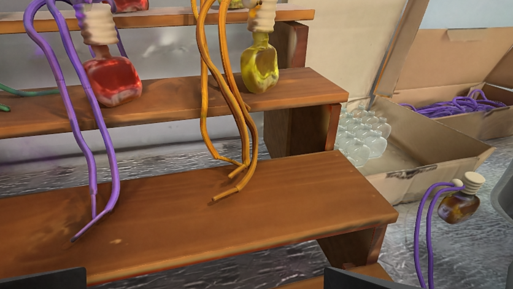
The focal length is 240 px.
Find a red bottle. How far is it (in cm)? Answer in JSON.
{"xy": [103, 70], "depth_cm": 16.2}
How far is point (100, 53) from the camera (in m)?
0.162
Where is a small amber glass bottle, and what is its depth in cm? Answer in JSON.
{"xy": [453, 212], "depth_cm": 27.5}
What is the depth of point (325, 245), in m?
0.243
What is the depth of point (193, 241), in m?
0.140
